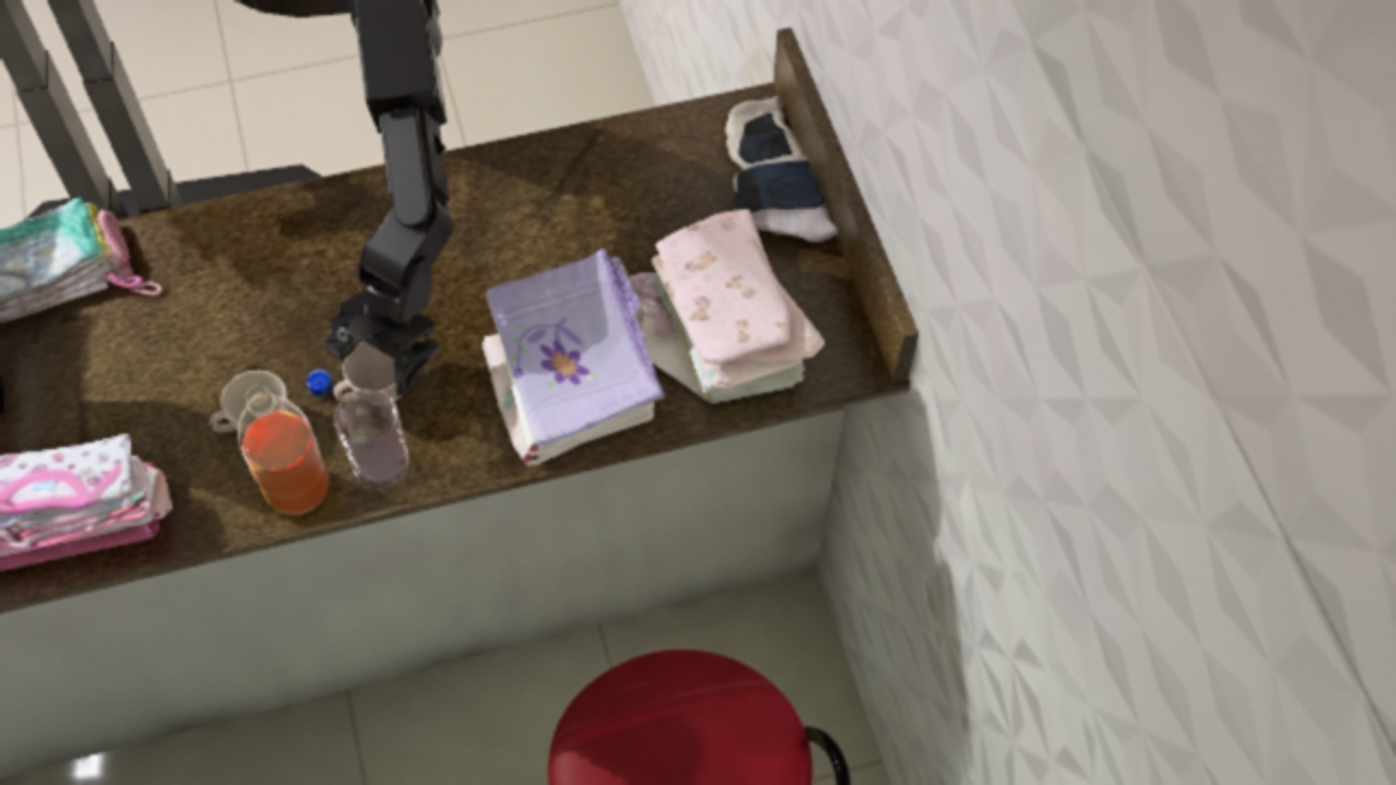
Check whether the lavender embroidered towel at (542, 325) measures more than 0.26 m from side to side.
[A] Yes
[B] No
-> [B]
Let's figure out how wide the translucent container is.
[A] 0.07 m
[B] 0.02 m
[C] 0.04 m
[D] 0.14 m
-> [A]
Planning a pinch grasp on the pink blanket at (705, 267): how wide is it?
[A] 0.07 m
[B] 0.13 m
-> [B]
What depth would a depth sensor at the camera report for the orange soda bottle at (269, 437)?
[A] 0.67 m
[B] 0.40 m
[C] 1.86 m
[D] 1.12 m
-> [C]
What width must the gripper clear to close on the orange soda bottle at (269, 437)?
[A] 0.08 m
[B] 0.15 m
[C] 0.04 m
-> [A]
